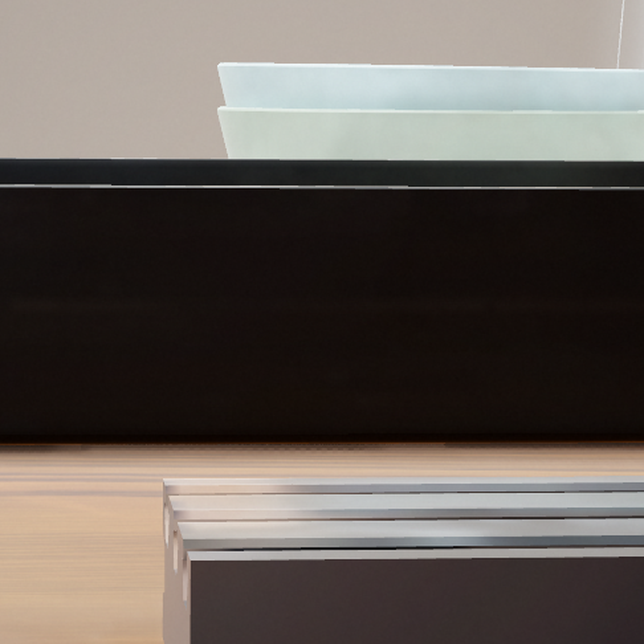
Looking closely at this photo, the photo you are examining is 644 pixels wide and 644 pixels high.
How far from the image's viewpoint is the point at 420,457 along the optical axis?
543mm

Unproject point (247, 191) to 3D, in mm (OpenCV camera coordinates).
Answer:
(-13, -22, 541)

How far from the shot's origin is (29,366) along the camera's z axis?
1.788ft

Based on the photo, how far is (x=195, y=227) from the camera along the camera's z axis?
21.34 inches

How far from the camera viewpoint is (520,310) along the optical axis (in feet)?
1.809

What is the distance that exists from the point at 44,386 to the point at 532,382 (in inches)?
3.31

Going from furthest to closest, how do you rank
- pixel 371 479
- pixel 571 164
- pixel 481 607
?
pixel 571 164 > pixel 371 479 > pixel 481 607

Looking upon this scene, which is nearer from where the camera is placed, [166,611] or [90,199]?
[166,611]

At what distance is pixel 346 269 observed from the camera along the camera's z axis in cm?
54.6

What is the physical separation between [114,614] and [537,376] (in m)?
0.186

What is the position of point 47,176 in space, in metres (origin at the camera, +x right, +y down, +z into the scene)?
(-0.062, -0.033, 0.720)

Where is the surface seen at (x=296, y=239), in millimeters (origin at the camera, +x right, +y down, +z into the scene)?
(-4, -14, 544)

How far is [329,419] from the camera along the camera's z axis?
0.553 m

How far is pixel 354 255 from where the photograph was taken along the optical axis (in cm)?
54.6

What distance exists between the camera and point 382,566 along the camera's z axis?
307 mm

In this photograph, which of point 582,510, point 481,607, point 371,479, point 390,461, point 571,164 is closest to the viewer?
point 481,607

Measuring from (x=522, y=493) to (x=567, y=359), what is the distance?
0.202 metres

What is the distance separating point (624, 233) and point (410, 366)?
0.043 metres

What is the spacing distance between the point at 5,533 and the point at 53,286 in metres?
0.100

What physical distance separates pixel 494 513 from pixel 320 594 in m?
0.040

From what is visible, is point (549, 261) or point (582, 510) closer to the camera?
point (582, 510)

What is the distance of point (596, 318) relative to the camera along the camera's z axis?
553mm

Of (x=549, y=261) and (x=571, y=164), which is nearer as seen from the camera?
(x=549, y=261)
